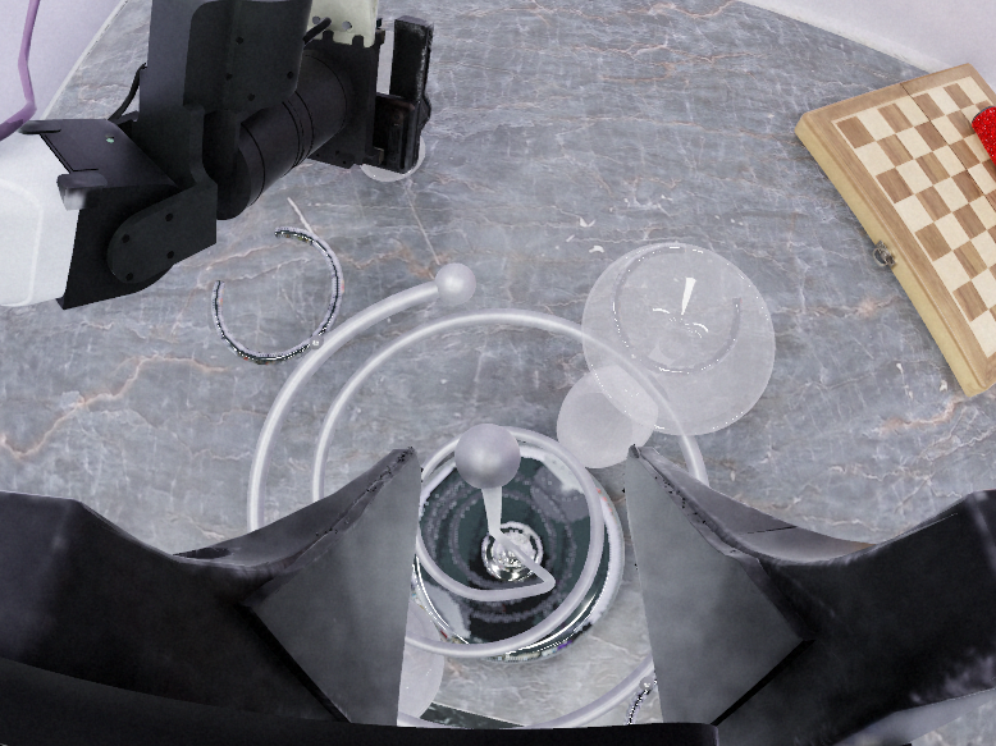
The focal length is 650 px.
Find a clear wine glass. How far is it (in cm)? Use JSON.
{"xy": [668, 316], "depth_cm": 21.9}
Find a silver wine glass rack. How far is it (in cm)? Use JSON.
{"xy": [533, 531], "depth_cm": 40.4}
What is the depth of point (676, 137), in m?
0.532
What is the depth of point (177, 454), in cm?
42.2
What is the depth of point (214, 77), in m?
0.227
